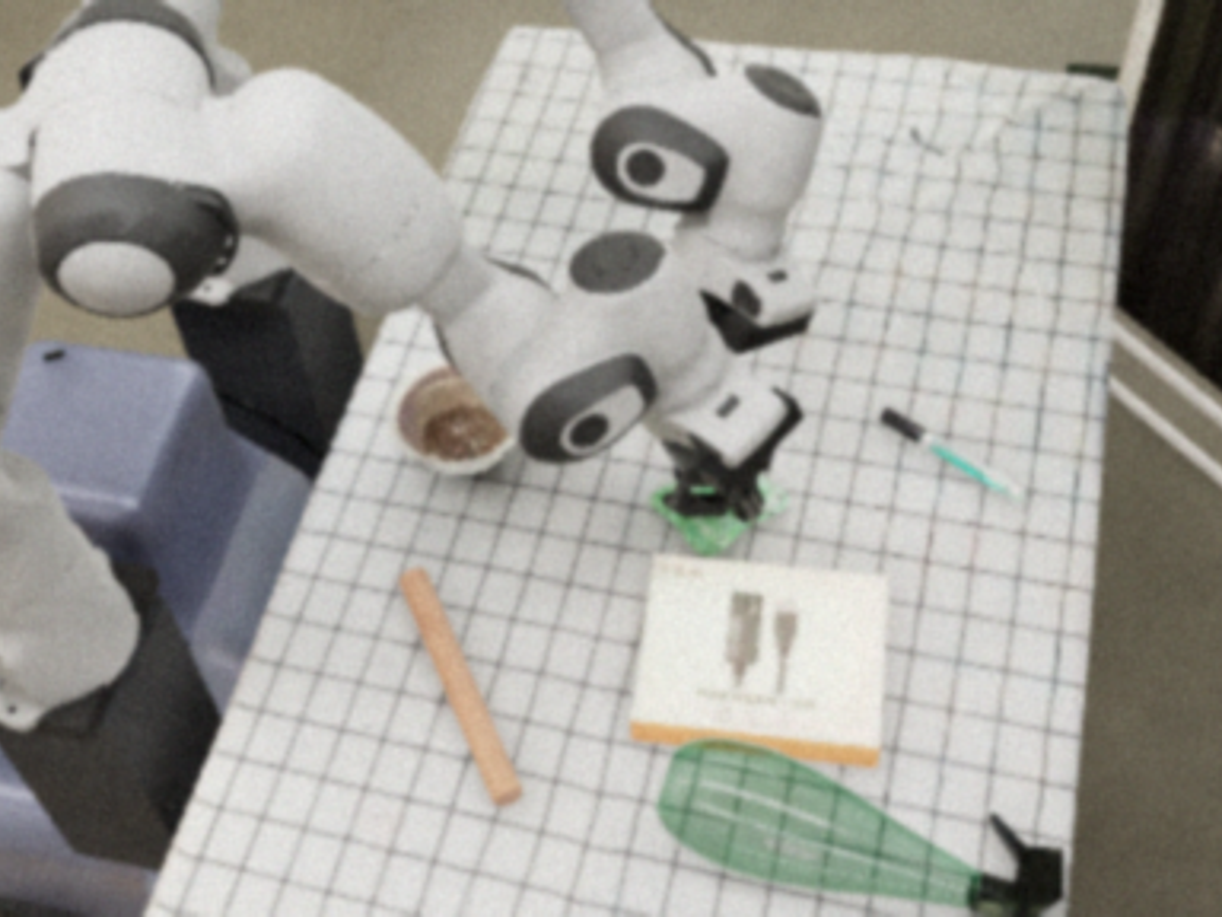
Let's figure out how wide the green spray bottle at (838,842) is.
a. 0.14 meters
b. 0.08 meters
-> b
From this vantage point, how far off is the green spray bottle at (838,842)?
a. 0.66 meters
b. 1.29 meters
-> b
Find the distance between the wooden stick and the camera.
a. 0.91 meters
b. 1.40 meters
-> b
What's the end-to-end length of the green spray bottle at (838,842)?
a. 0.25 meters
b. 0.11 meters
c. 0.17 meters
-> a
What distance is the bowl at (405,396) from the camera at?
a. 1.15 meters
b. 3.28 meters
c. 1.63 meters
d. 2.31 meters
-> c
